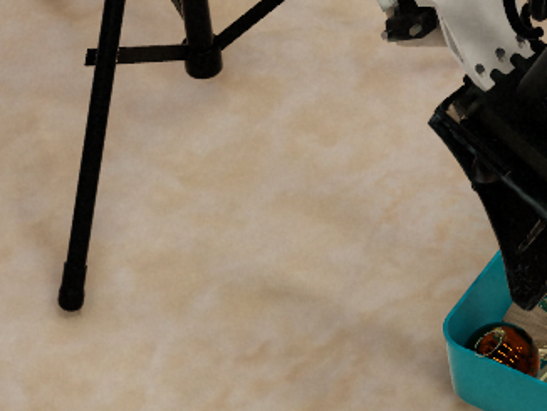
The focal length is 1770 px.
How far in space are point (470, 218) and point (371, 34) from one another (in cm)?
19.8

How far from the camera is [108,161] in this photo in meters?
1.212

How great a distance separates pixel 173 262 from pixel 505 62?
317 millimetres

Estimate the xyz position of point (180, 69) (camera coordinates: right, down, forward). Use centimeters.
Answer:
(-6.7, -9.7, 127.3)

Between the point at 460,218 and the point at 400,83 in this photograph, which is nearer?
the point at 460,218

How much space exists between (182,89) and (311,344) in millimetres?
257

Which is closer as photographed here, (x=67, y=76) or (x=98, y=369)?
(x=98, y=369)

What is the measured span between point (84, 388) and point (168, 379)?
0.169ft

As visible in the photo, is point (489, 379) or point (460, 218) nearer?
point (489, 379)

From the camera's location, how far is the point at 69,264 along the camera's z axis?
110.5 centimetres

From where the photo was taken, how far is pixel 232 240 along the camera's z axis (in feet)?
3.772

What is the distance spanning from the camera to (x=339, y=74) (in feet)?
4.112

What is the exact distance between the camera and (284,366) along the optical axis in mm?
1072

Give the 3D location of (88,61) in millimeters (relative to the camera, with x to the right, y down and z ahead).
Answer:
(-114, -88, 1086)

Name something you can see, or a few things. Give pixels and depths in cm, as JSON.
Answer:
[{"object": "black music stand", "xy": [195, 52], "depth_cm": 117.7}]

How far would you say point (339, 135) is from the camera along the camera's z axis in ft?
3.971

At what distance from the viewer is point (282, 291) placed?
3.659 feet

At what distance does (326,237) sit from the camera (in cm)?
114.4
